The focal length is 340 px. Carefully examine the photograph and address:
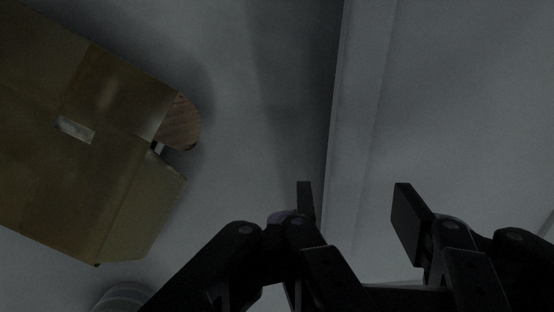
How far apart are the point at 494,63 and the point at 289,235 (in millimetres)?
153

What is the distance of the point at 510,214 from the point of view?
263mm

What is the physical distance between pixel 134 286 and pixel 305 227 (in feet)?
0.868

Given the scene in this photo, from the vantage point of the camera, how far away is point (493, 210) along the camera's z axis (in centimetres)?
25.9

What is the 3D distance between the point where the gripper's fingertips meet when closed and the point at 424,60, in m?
0.083

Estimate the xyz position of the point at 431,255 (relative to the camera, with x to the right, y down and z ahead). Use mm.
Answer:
(58, 37, 129)

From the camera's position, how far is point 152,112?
0.213 meters

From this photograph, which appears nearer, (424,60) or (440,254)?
(440,254)

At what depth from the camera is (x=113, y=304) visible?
293mm

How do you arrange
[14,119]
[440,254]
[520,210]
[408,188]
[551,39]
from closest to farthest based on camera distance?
1. [440,254]
2. [408,188]
3. [551,39]
4. [14,119]
5. [520,210]

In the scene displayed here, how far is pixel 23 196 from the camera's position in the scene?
0.238 metres

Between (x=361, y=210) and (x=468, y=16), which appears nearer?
(x=468, y=16)

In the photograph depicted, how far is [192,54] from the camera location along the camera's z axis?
262mm

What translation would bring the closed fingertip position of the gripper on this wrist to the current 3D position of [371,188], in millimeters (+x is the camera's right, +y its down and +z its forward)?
(28, 1, 64)

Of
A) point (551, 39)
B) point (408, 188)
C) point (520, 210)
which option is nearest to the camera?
point (408, 188)

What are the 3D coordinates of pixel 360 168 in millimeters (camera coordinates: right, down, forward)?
(52, 8, 215)

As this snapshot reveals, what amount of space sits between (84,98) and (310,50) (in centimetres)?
15.9

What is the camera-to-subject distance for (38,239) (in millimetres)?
255

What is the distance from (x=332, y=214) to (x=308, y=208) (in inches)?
4.13

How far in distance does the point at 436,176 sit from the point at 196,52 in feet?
0.638

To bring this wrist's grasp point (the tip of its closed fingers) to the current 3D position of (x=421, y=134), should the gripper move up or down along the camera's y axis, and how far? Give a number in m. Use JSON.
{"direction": "up", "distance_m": 0.034}

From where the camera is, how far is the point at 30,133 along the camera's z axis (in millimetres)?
215

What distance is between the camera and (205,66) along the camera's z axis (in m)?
0.265

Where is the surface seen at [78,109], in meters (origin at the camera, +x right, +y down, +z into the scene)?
(-0.119, -0.028, 0.206)

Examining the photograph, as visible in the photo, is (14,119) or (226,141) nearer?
(14,119)

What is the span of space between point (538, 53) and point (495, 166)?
7.8cm

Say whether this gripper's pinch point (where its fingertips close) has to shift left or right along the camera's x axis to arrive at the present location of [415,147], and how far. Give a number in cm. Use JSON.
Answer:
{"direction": "right", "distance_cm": 5.0}
